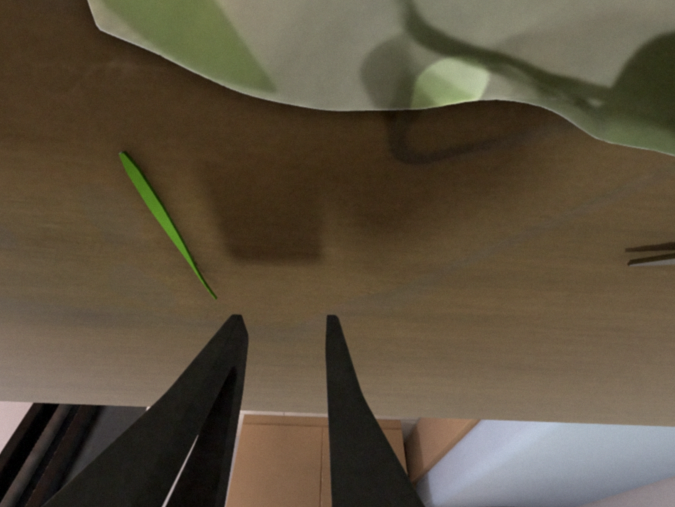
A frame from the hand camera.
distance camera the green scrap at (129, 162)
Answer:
127 mm
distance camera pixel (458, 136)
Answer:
122 mm
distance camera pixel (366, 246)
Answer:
160 mm
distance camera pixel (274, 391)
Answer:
274 mm
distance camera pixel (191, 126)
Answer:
120 mm
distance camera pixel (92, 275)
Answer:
175 mm
